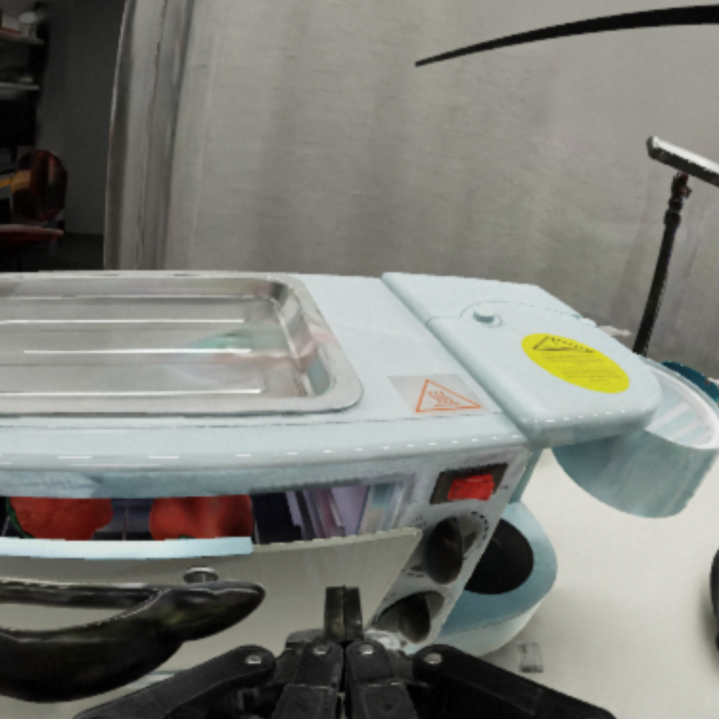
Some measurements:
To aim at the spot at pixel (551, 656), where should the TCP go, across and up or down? Right by 156 mm, down by 128 mm
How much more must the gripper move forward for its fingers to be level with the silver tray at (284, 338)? 83 mm
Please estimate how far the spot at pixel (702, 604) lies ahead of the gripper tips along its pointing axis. 144 mm
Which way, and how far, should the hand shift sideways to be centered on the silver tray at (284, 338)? Left by 28 mm
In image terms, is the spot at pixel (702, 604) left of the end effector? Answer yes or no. No
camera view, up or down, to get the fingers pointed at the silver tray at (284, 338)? Up
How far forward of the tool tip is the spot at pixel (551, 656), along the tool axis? 113 mm
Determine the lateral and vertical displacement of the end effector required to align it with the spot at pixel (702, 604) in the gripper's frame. Right by 340 mm, down by 140 mm
